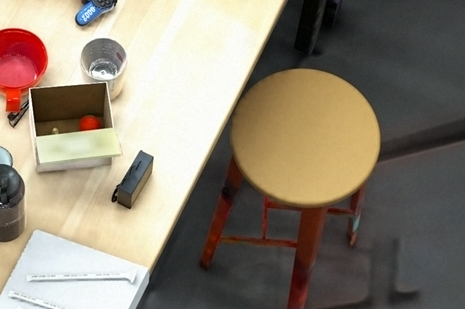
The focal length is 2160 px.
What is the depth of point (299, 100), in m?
4.839
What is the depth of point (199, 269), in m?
5.382
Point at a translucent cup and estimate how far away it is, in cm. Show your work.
Location: (97, 52)
Edge pixels: (80, 57), (127, 57)
Size in pixels = 127 − 80 = 47 px
Real size ≈ 9.4 cm
Depth = focal length × real size / size in pixels = 2160 × 9.4 / 47 = 432.0 cm
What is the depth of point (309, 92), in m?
4.849
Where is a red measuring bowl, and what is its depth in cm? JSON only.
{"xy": [17, 49], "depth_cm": 446.7}
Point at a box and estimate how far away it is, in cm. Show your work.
Location: (74, 101)
Edge pixels: (30, 130), (112, 122)
Size in pixels = √((112 − 30)² + (130 − 122)²) = 82 px
Real size ≈ 16.6 cm
Depth = focal length × real size / size in pixels = 2160 × 16.6 / 82 = 437.3 cm
